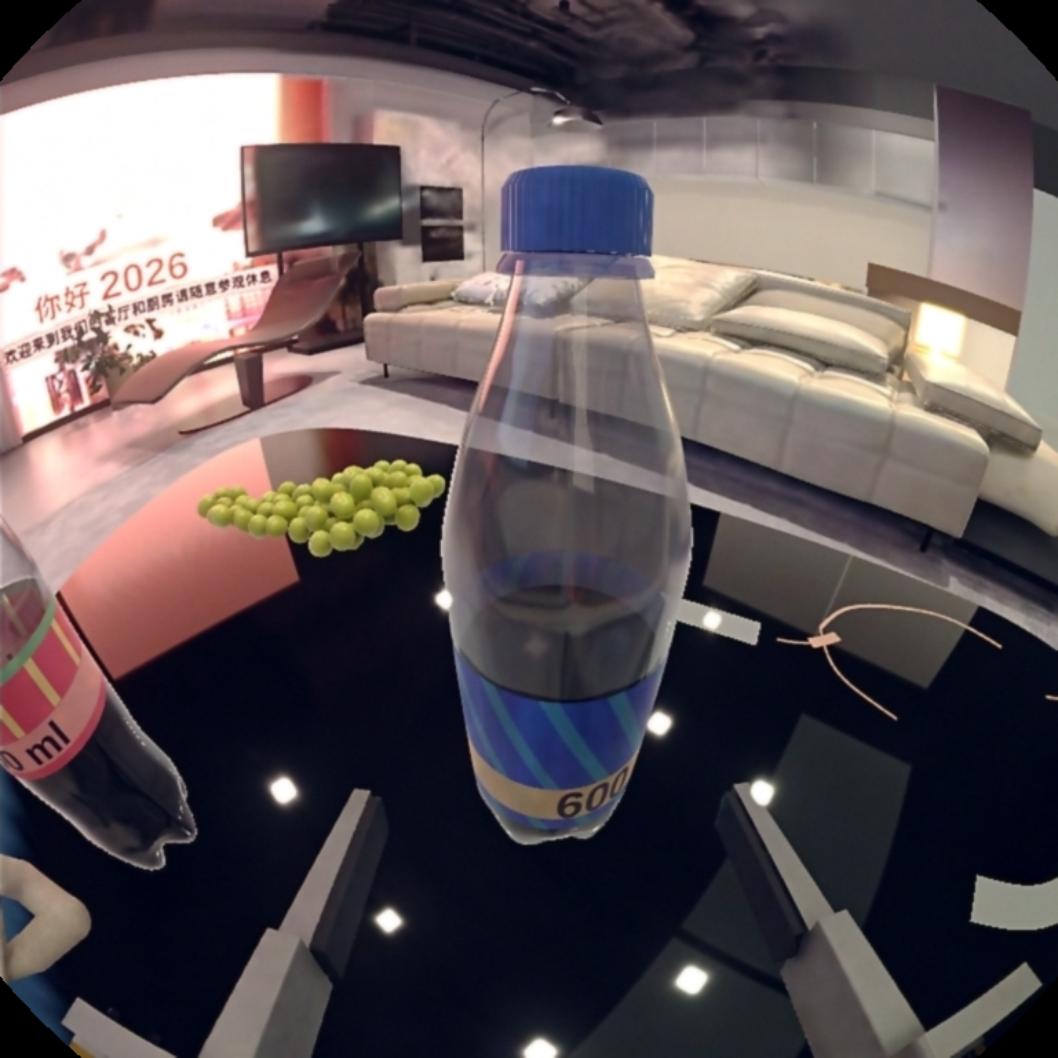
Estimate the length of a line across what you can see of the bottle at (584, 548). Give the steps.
Real size ≈ 5.6 cm
Edges: (440, 548), (691, 548)
Size in the image = 691 - 440 = 251 px
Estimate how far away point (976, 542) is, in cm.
87.0
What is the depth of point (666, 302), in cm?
172.3
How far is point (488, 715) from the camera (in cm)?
12.2
